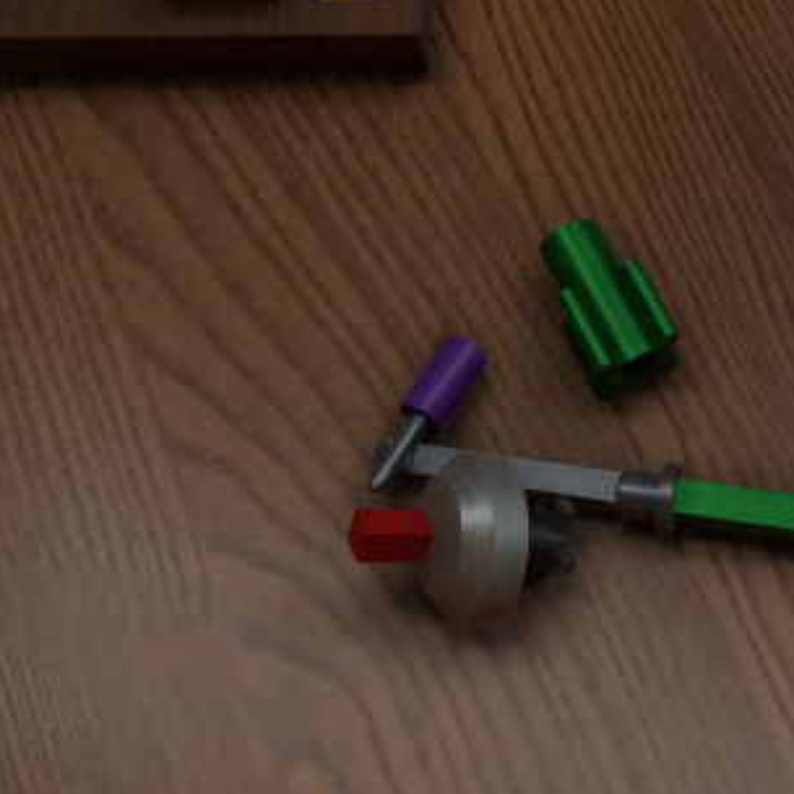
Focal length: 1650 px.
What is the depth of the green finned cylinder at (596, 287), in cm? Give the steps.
Actual size ≈ 4.8 cm
Opposite edges: (564, 226), (644, 377)
Size in pixels = √((644 − 564)² + (377 − 226)²) = 171 px
Depth = focal length × actual size ÷ size in pixels = 1650 × 4.8 ÷ 171 = 46.3 cm
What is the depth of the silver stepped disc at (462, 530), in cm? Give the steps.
Actual size ≈ 4.0 cm
Opposite edges: (433, 476), (507, 613)
Size in pixels = √((507 − 433)² + (613 − 476)²) = 156 px
Depth = focal length × actual size ÷ size in pixels = 1650 × 4.0 ÷ 156 = 42.3 cm
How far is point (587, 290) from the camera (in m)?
0.463
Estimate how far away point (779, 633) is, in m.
0.444
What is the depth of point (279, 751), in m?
0.438
